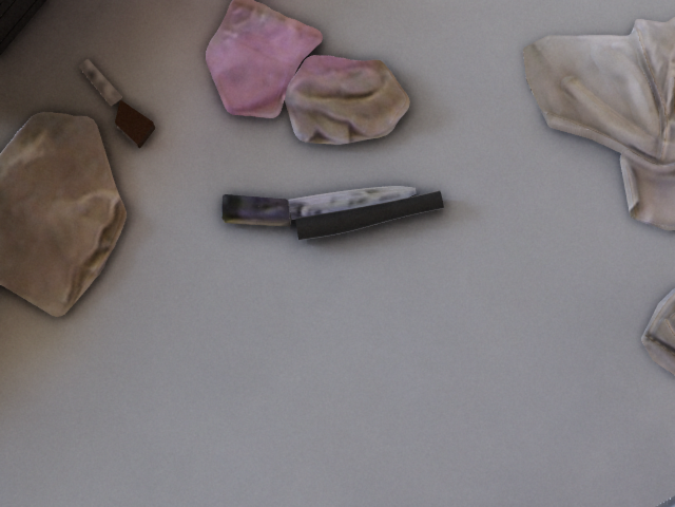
Question: depth from camera for the black marker pen near (x=423, y=201)
Tell me briefly.
Answer: 1.8 m or so.

Question: Looking at this photo, what's the depth of the small dark brown utensil near (x=137, y=135)? Tell me briefly.
Answer: Close to 1.9 m.

Question: Does the spot at (x=648, y=332) sit beyond the 0.96 m mark from the camera? Reply YES or NO.
Answer: YES

Question: In this picture, how far from the camera is the long narrow utensil near (x=315, y=206)? Tell me briefly.
Answer: Roughly 1.8 m from the viewpoint.

Question: distance camera the crumpled brown rag near (x=61, y=227)
Tell me briefly.
Answer: About 1.9 m.

Question: The spot at (x=261, y=67) is how far from the camera? Tell me briefly.
Answer: I'd estimate 1.9 m.

Question: Looking at this photo, what's the depth of the spot at (x=625, y=108)? Tell me briefly.
Answer: 1.9 m, roughly.

